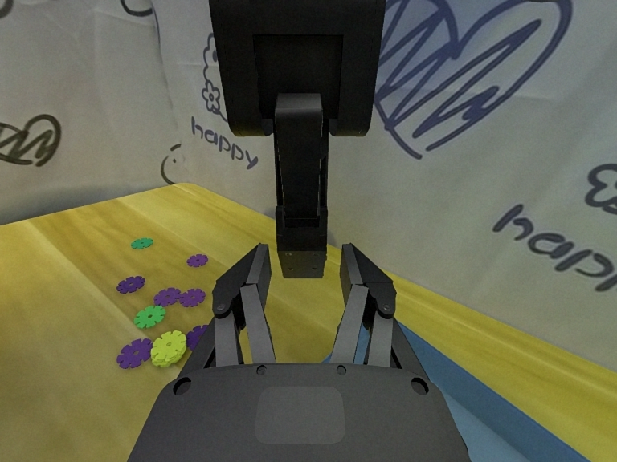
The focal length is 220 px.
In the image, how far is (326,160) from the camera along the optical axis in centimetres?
11.4

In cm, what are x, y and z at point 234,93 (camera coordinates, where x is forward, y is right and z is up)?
(7.8, -2.6, 4.8)

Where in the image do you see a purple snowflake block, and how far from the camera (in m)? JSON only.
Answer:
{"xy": [141, 349], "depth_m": 0.245}

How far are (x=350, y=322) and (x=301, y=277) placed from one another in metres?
0.056

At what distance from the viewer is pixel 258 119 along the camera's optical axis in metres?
0.083

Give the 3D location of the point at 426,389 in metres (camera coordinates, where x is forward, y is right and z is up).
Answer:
(0.065, 0.034, -0.046)

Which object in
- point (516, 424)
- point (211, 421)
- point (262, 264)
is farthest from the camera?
point (516, 424)

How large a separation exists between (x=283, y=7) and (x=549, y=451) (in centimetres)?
35.8

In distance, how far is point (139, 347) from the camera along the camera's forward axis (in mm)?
246

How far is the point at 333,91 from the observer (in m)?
0.080

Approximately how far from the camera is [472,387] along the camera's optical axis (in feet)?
0.743

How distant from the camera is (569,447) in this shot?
0.607ft

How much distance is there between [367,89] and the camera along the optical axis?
78 millimetres

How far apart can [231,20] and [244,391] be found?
0.360 feet

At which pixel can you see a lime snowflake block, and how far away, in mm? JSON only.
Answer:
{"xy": [174, 339], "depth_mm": 249}

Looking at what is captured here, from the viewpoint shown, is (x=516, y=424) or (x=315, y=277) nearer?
(x=315, y=277)

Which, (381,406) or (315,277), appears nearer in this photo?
(381,406)

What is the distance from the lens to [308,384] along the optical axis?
0.212ft

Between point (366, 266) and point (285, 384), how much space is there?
3.13 inches

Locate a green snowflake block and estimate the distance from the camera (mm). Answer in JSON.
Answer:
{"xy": [142, 318], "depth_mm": 275}
